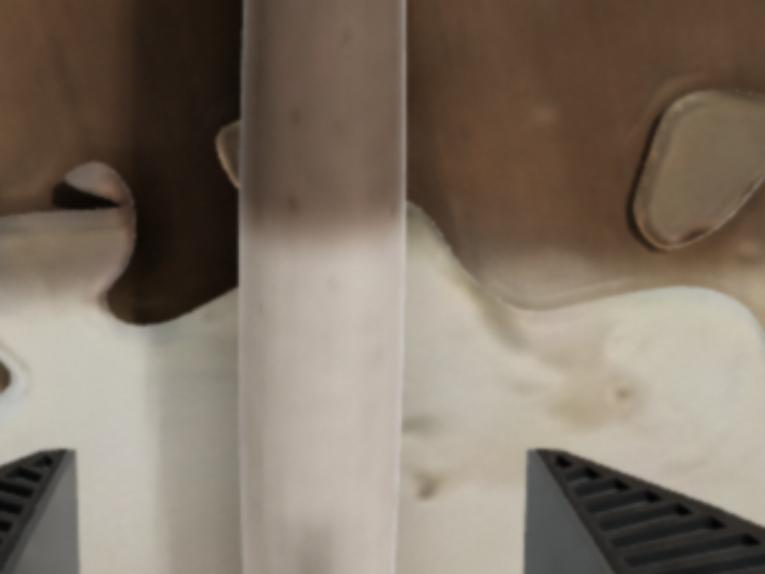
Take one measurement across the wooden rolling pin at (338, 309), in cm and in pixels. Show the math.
Real span ~ 2.5 cm
Opposite edges: (239, 309), (403, 309)
Apparent span = 403 - 239 = 164 px
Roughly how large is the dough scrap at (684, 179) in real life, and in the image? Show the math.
Real span ~ 2.9 cm
Opposite edges: (640, 229), (761, 93)
Apparent span = sqrt((761 - 640)**2 + (229 - 93)**2) = 182 px
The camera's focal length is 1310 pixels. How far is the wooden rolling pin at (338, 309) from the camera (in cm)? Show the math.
Depth = focal length * real span / apparent span = 1310 * 2.5 / 164 = 20.0 cm
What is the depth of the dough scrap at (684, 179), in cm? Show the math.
Depth = focal length * real span / apparent span = 1310 * 2.9 / 182 = 20.9 cm
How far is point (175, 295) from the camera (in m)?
0.224
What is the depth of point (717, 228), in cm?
21.9
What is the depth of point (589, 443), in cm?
22.8
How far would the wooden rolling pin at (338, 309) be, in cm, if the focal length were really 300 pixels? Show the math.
Depth = focal length * real span / apparent span = 300 * 2.5 / 164 = 4.6 cm
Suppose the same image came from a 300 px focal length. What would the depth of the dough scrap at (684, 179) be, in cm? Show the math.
Depth = focal length * real span / apparent span = 300 * 2.9 / 182 = 4.8 cm
